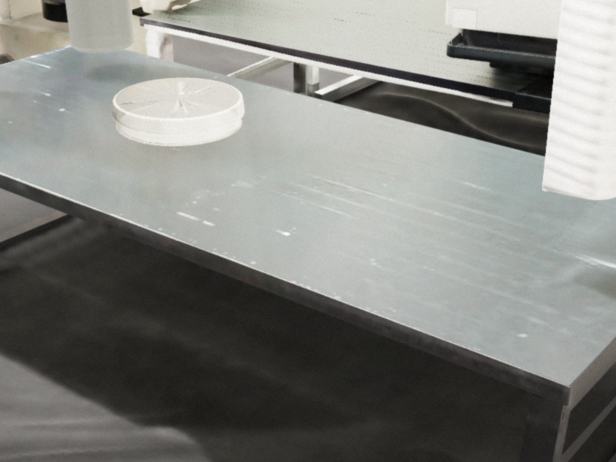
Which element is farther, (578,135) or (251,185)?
(251,185)

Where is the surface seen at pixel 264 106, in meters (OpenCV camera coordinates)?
(-0.033, -0.095, 0.819)

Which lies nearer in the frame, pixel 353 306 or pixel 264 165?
pixel 353 306

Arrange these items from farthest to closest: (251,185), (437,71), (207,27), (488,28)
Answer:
(207,27) > (437,71) > (488,28) > (251,185)

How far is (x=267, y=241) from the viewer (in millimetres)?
610

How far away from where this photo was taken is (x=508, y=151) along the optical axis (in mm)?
739

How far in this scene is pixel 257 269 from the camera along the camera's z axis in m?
0.580

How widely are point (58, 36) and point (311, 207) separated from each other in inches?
22.09

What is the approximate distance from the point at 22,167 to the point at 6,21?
51.1 cm

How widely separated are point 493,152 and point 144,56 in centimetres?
34.9

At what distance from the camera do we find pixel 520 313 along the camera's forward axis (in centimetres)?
53.9

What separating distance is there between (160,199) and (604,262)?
0.269 meters

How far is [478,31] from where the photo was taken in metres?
0.848

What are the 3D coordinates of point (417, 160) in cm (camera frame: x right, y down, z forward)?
(7.4, -4.7, 72.2)

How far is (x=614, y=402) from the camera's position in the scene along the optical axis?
1.992ft

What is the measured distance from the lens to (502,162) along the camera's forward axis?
721 mm

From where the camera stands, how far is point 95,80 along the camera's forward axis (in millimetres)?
873
